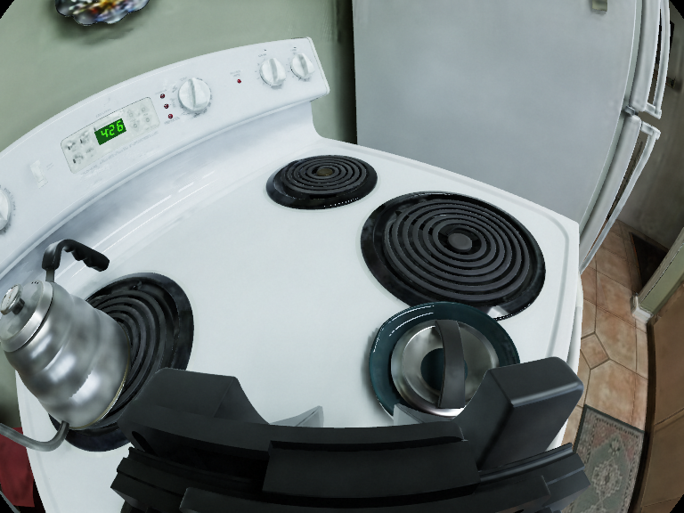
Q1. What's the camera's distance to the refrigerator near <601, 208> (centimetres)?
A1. 46.4

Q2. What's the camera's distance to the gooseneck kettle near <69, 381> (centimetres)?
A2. 14.7

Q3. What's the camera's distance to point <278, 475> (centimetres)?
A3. 3.0

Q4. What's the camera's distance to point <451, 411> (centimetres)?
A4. 18.1

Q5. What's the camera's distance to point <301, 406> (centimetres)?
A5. 21.0

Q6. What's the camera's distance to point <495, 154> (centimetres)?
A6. 59.1

